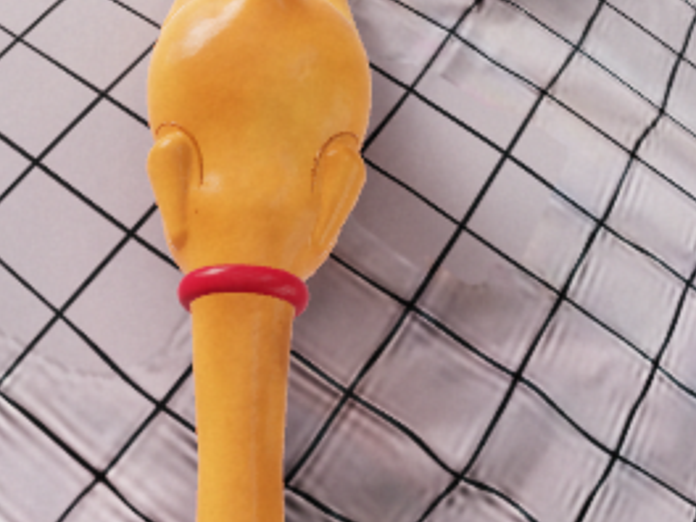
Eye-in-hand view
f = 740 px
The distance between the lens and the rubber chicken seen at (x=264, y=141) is 22 cm.
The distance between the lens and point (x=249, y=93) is 21 cm.
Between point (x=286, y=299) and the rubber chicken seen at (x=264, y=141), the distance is 5 cm.
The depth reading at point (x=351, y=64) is 23 cm.
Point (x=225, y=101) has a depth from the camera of 21 cm.
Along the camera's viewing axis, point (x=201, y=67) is 21 cm out.
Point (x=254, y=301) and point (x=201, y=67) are 7 cm apart.
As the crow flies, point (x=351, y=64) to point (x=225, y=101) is 4 cm.
